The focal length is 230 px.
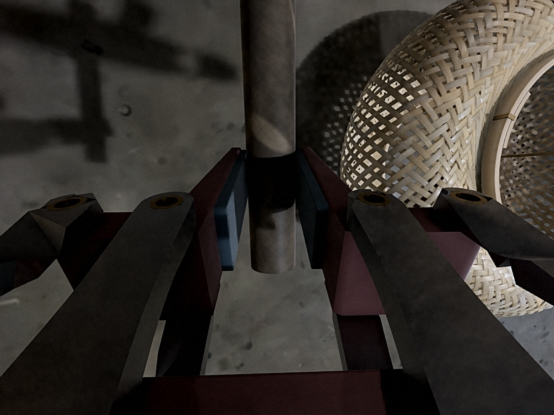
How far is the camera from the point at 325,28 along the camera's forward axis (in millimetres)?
367

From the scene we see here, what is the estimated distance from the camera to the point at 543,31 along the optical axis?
0.233 metres

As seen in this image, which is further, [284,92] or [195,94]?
[195,94]

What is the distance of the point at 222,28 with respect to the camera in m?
0.344

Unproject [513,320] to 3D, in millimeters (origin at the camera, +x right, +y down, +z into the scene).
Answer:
(522, 250, 518)

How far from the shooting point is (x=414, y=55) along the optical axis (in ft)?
0.824

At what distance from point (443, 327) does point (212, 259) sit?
0.044 meters

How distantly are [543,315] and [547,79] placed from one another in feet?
1.645

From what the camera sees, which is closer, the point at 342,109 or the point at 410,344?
the point at 410,344

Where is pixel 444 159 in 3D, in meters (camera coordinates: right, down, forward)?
(0.169, -0.049, 0.238)

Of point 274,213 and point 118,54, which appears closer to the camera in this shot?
point 274,213

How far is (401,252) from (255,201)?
7.4 cm

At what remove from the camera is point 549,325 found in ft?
1.765

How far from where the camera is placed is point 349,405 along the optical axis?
0.020 m

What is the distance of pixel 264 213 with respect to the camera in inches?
3.87

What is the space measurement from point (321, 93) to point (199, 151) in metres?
0.216

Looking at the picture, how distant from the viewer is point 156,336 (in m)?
0.393

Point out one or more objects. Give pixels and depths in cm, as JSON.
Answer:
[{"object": "stick", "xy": [277, 90], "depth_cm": 9.2}, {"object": "large round bamboo basket", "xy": [489, 121], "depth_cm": 23.7}]
